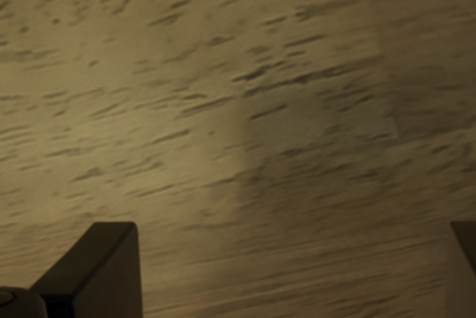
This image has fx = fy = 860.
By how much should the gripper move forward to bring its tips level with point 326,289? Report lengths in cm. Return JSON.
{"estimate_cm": 7.4}
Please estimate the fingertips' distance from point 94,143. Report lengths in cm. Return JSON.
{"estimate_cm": 9.2}
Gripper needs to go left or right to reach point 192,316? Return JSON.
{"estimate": "left"}
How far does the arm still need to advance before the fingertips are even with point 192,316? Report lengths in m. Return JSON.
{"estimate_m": 0.073}
